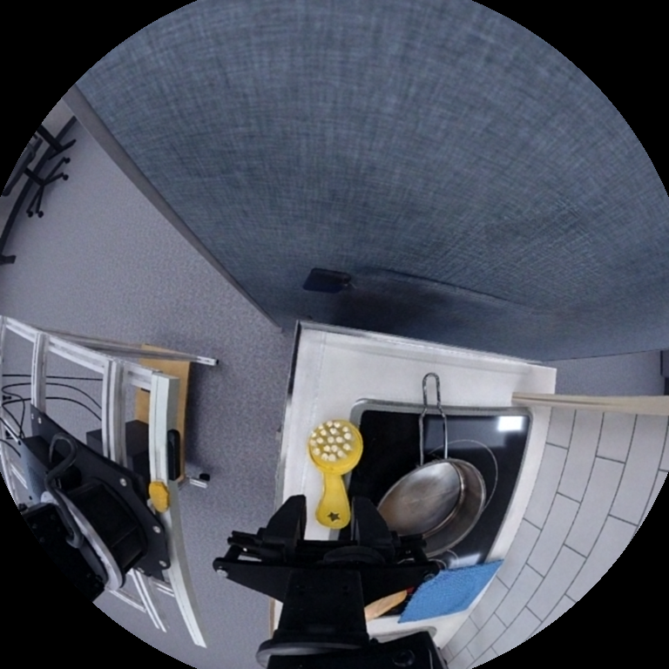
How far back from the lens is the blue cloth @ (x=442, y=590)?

About 15.4 cm

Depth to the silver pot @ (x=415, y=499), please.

About 17.2 cm

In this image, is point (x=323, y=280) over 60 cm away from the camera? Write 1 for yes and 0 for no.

0

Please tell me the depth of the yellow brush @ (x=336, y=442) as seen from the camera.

About 17.0 cm

